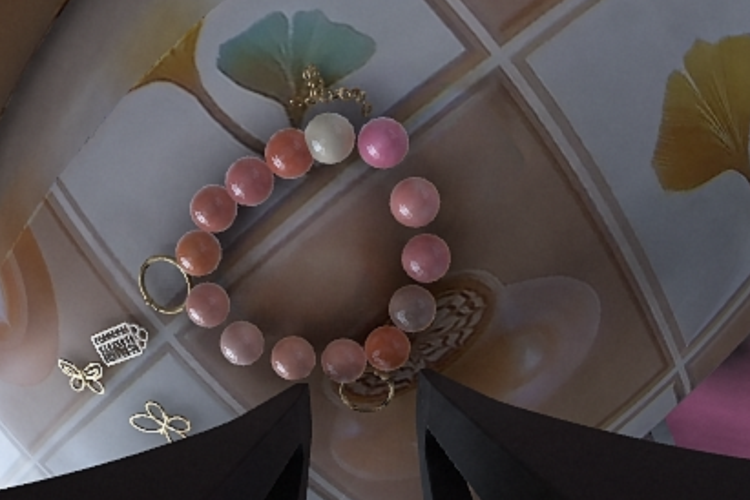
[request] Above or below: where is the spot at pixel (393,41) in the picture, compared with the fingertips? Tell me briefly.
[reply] The spot at pixel (393,41) appears above the fingertips in the picture.
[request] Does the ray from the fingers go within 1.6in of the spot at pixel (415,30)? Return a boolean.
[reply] False
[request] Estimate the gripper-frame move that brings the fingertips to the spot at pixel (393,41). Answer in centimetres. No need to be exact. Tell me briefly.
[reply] It's 1cm right, 8cm up and 1cm forward.
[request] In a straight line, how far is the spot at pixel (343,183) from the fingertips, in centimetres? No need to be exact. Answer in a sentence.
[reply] Measured at the fingertips, my distance to the spot at pixel (343,183) is 5cm.
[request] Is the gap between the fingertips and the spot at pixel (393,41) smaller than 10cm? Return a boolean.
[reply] True
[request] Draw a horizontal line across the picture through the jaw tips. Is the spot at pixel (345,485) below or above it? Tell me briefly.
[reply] In the picture, the spot at pixel (345,485) is below the jaw tips.
